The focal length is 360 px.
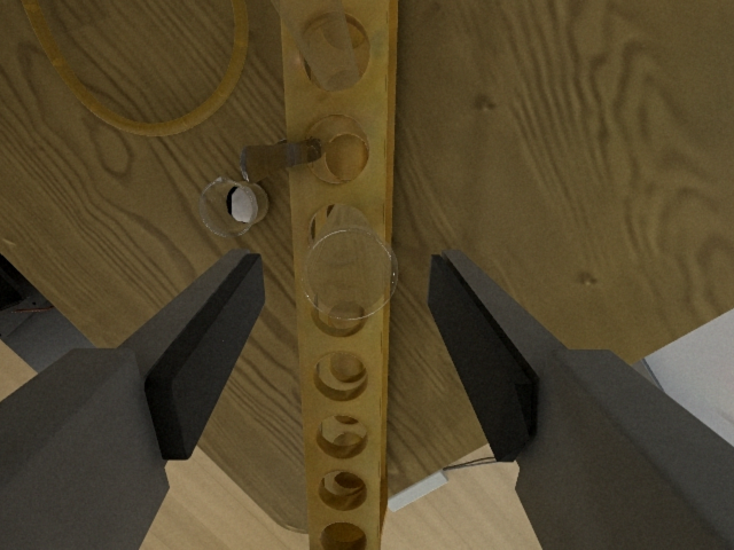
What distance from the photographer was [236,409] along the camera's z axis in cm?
33.9

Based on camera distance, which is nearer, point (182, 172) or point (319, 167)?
point (319, 167)

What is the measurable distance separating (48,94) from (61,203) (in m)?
0.081

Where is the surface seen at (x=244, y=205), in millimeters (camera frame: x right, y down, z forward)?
(-89, -50, 256)

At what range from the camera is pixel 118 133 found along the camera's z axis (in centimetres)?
26.8

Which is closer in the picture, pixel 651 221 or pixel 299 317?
pixel 299 317

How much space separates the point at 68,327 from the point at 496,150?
849 millimetres

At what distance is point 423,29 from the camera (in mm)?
255

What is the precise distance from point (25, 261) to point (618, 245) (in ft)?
1.626

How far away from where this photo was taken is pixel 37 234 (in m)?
0.288

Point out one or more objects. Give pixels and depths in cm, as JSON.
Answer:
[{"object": "yellow rubber tube", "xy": [145, 130], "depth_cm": 25.9}, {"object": "glass test tube", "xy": [354, 251], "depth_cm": 14.9}, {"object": "small clear beaker", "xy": [227, 225], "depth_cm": 25.8}]

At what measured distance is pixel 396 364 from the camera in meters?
0.328

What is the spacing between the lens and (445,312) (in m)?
0.069

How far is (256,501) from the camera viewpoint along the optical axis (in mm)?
370

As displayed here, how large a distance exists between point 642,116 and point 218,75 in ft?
1.023

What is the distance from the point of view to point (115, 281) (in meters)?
0.301

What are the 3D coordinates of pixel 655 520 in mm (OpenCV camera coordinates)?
(20, 17, 26)
